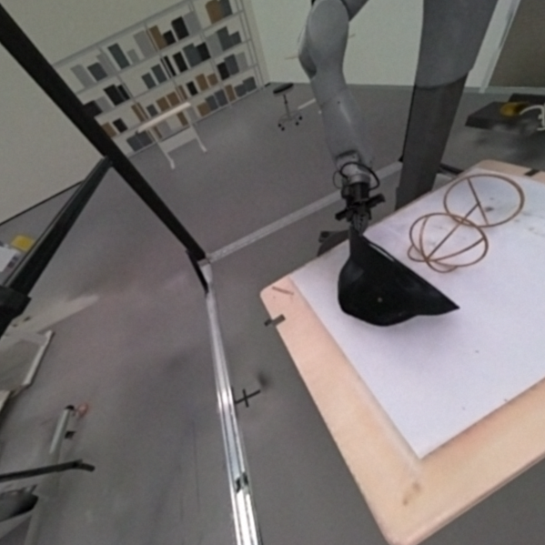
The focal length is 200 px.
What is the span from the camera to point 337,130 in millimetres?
561

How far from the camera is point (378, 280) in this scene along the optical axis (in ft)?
1.331

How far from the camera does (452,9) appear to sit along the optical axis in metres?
0.527

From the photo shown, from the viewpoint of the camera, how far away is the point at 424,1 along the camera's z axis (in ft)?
1.834

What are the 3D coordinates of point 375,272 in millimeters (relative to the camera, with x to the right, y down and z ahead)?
(203, -2, 405)

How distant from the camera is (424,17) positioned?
0.581m

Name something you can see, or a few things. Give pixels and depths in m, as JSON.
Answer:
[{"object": "black bucket hat", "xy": [374, 275], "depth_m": 0.410}, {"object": "gold wire hat stand", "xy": [515, 185], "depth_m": 0.476}]

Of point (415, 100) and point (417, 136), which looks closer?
point (415, 100)

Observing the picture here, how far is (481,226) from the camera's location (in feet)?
1.920

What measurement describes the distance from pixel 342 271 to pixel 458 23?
29.65 inches

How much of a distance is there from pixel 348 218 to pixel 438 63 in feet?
1.853

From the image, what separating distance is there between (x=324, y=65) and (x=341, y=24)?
0.071m

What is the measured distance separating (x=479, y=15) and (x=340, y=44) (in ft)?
1.475

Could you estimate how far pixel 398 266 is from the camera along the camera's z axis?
34.8 centimetres

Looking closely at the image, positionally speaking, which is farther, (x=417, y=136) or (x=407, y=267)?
(x=417, y=136)

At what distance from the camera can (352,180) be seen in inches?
23.10

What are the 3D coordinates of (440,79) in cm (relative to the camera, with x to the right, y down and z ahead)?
(53.3, -61.5, 63.8)

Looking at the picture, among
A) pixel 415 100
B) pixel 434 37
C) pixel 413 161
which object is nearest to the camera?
pixel 434 37
